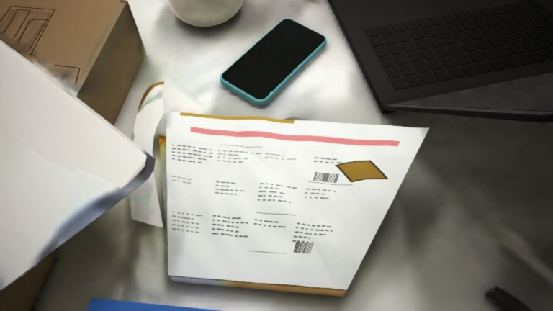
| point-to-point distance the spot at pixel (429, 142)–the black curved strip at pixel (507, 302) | 17.8 centimeters |
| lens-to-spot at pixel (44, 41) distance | 43.5 centimeters |
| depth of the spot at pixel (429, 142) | 46.3 centimeters |
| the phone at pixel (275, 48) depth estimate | 52.9 centimeters |
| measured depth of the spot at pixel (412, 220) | 41.3 centimeters |
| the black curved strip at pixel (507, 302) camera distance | 35.6 centimeters |
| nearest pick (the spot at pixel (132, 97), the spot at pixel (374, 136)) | the spot at pixel (374, 136) |
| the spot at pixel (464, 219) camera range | 41.3 centimeters |
